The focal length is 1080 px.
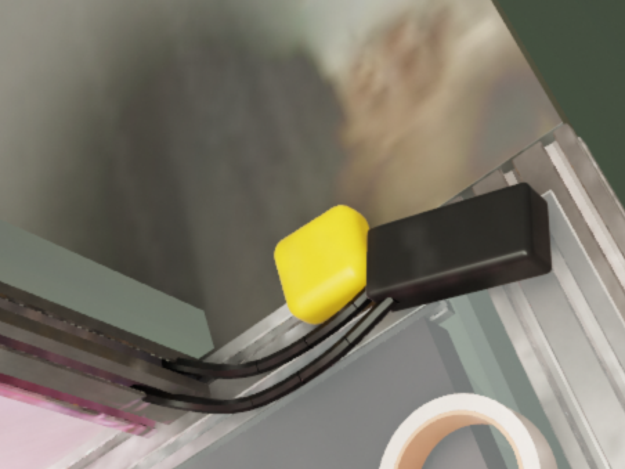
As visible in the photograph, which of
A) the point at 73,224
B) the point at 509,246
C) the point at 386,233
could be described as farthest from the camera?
the point at 73,224

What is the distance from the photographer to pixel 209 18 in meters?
0.886

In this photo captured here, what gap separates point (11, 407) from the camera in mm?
720

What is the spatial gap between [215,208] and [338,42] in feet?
0.499

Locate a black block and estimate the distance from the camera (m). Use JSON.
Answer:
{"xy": [469, 258], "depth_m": 0.607}

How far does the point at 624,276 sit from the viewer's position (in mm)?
601

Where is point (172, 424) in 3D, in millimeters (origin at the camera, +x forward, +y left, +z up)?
(743, 96, -130)

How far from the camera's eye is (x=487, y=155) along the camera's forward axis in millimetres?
677

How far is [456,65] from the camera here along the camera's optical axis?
71.7 centimetres

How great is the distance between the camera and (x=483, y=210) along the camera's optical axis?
2.015 feet

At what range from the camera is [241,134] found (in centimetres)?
81.5

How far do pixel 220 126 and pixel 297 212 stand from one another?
0.120 meters

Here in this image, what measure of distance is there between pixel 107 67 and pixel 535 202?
47.2 cm

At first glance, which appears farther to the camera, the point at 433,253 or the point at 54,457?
the point at 54,457

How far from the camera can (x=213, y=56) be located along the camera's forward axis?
86.6 centimetres

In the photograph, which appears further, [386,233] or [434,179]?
[434,179]

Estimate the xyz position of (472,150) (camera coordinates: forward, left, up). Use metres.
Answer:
(0.685, -0.102, 0.054)

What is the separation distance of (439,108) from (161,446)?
296 mm
